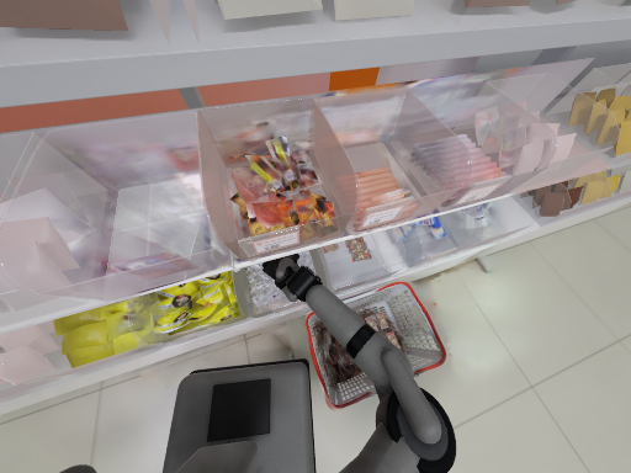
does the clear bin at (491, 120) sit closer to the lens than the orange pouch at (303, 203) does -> No.
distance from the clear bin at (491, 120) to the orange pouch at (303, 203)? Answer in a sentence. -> I'd say 56.6 cm.
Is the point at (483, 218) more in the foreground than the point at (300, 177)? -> No.
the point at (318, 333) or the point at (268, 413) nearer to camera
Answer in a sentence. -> That's the point at (268, 413).
